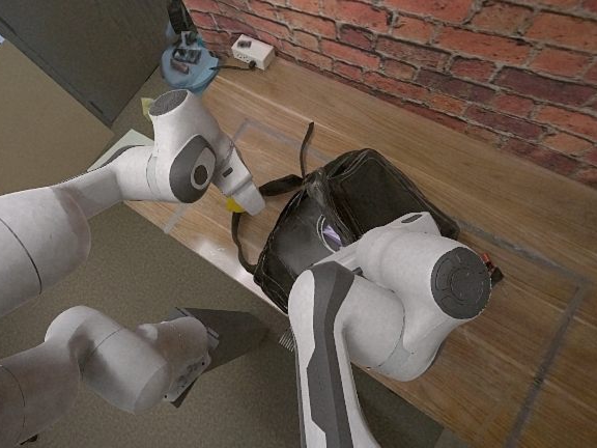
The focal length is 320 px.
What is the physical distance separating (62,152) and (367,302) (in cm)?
225.9

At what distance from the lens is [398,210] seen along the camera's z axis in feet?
2.512

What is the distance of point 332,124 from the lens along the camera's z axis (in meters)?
1.039

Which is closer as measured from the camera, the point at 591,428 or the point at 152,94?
the point at 591,428

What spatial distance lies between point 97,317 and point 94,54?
6.531 feet

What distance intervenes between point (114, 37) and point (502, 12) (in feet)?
7.030

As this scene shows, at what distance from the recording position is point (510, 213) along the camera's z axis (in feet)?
3.019

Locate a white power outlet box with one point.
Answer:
[246, 52]

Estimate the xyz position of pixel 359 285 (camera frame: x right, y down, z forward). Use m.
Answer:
(0.065, 0.069, 0.360)

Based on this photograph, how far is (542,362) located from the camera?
2.672ft

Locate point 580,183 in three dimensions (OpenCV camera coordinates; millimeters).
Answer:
(749, -110, 930)

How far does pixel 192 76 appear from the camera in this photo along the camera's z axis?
1669mm

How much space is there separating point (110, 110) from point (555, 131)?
95.07 inches

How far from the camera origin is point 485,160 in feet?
3.175

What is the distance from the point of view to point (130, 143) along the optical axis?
5.708ft

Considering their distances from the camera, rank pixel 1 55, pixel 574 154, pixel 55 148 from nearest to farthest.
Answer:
pixel 574 154 < pixel 1 55 < pixel 55 148

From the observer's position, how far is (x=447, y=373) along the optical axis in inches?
32.23
